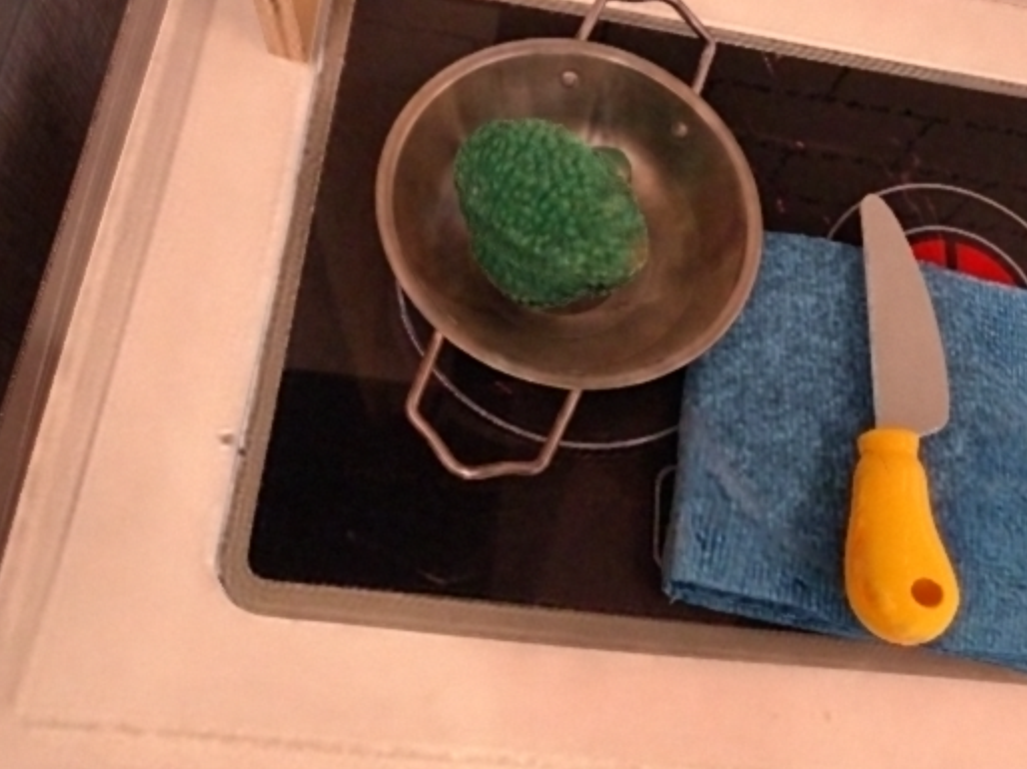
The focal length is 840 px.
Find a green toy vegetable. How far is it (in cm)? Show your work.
Pixel: (546, 190)
Edges: (528, 118), (573, 301)
Size in pixels = √((573 - 528)² + (301 - 118)²) = 188 px
Physical size ≈ 4.7 cm
Distance from the camera = focal length · physical size / size in pixels = 840 · 4.7 / 188 = 21.0 cm
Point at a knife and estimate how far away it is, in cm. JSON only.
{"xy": [902, 540], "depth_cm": 20.2}
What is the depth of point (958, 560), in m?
0.222
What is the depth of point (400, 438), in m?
0.217
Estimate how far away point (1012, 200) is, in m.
0.270
